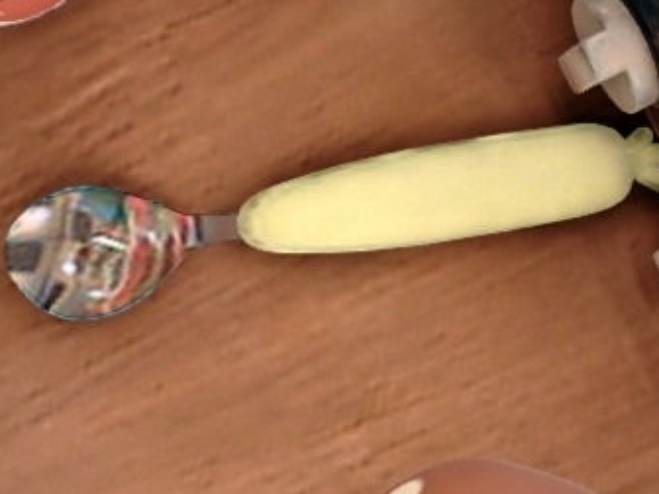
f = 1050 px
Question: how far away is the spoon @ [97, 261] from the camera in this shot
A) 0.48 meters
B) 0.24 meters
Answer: B)

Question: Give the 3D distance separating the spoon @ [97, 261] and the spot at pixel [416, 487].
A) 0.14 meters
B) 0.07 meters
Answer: A)

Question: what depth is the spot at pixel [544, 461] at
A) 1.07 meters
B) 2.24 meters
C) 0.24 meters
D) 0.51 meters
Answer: C)

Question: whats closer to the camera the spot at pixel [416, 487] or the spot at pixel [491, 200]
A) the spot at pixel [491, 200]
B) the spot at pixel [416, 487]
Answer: B)

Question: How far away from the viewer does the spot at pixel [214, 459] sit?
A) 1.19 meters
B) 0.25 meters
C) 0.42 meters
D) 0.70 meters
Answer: B)

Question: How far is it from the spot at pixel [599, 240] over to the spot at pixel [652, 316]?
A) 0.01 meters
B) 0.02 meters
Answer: B)

